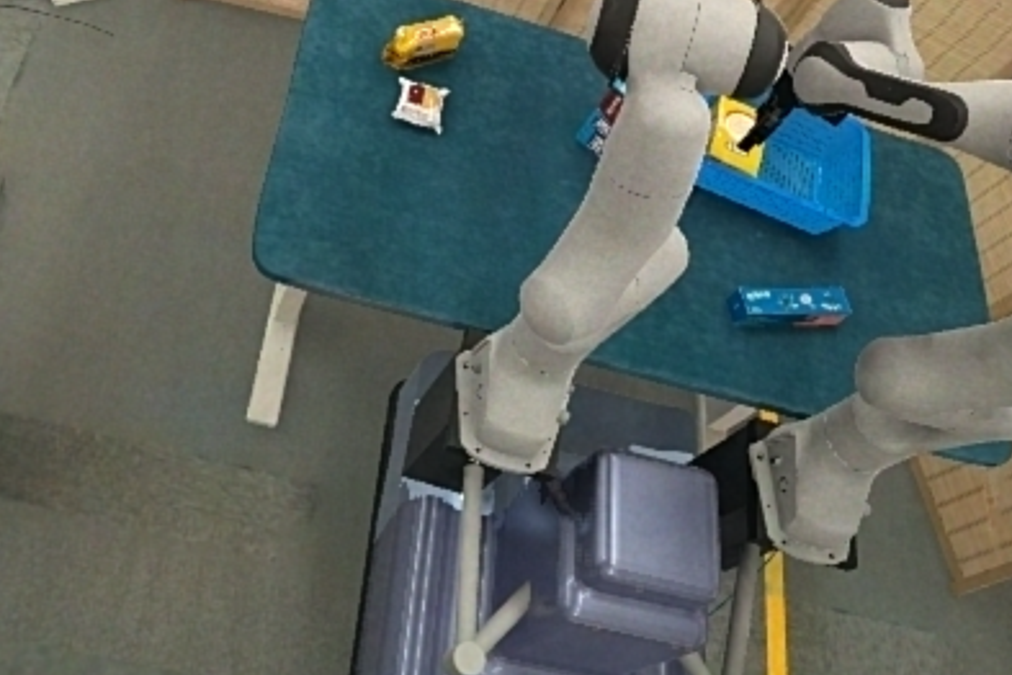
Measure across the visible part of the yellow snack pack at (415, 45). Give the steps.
Real size ≈ 15.0 cm
Endpoints: (383, 52), (463, 35)
Size in pixels = sqrt((463 - 383)^2 + (52 - 35)^2) = 82 px
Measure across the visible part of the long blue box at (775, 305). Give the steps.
Real size ≈ 22.6 cm
Endpoints: (726, 305), (849, 305)
Size in pixels = 849 - 726 = 123 px
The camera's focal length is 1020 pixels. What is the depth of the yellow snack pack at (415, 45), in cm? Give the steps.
Distance = focal length * real size / size in pixels = 1020 * 15.0 / 82 = 186.6 cm
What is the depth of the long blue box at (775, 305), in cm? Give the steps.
Distance = focal length * real size / size in pixels = 1020 * 22.6 / 123 = 187.4 cm
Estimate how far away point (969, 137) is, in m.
1.222
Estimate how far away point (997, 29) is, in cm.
237.4
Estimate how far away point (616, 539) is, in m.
1.490
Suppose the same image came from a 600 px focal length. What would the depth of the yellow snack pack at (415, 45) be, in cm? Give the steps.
Distance = focal length * real size / size in pixels = 600 * 15.0 / 82 = 109.8 cm
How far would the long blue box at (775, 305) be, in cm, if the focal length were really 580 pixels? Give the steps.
Distance = focal length * real size / size in pixels = 580 * 22.6 / 123 = 106.6 cm
